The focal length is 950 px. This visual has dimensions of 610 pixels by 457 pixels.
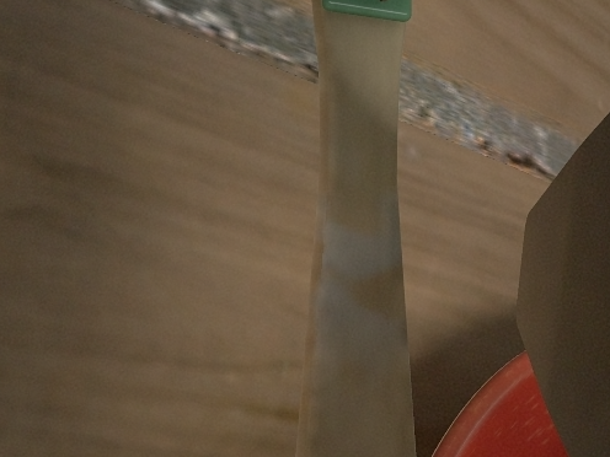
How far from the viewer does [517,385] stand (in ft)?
0.700

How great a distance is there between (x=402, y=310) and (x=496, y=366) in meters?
0.197

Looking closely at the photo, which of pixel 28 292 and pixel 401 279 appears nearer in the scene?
pixel 401 279

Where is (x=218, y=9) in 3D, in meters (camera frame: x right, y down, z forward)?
(-0.022, -0.057, 0.245)

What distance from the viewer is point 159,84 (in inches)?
9.12

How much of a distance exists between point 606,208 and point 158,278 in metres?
0.167

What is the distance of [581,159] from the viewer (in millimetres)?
70

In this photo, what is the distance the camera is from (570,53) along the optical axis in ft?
1.076

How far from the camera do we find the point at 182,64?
236 mm

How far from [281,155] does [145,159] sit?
39mm

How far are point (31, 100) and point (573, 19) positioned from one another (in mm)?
203

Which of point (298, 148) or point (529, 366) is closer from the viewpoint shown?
point (529, 366)

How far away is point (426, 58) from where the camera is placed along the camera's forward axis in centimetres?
28.7

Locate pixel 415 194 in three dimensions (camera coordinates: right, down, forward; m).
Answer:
(0.032, -0.010, 0.274)

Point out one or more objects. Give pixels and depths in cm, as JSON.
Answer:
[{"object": "wooden brush", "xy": [340, 366], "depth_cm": 8.8}]

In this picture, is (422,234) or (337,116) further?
(422,234)

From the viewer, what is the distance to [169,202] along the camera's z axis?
0.227 meters

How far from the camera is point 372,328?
0.090 metres
